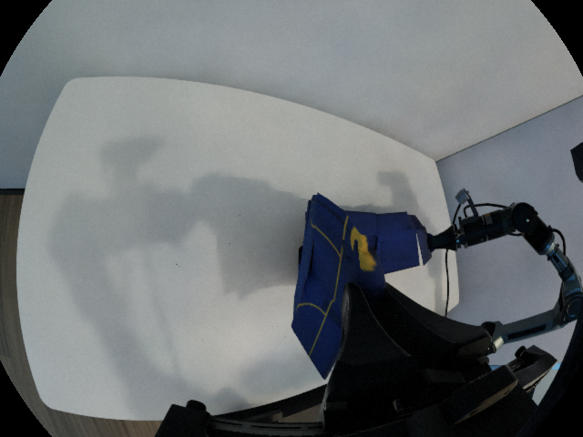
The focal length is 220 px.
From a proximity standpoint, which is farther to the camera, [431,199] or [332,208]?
[431,199]

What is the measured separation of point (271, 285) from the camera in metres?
0.339

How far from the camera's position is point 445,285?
2.014 ft

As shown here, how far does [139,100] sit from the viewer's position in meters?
0.294

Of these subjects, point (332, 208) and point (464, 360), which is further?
point (332, 208)

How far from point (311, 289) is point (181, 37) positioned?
428mm

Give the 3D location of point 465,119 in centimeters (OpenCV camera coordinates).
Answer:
(55.7, -31.5, 51.1)

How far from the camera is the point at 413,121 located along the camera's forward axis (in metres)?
0.553

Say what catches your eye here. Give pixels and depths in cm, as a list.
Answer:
- folded navy blue cloth (341, 243): 14.7 cm

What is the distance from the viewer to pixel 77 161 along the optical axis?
22.6 cm

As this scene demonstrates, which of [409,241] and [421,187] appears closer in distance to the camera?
[409,241]

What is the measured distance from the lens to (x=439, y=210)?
0.691 metres

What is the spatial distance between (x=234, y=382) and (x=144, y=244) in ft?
0.801

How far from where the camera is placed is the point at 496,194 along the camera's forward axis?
0.585m

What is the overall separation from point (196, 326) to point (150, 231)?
14.8 centimetres

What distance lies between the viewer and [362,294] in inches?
3.91

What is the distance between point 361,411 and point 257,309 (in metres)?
0.292

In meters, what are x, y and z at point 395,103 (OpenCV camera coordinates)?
(0.268, -0.296, 0.479)
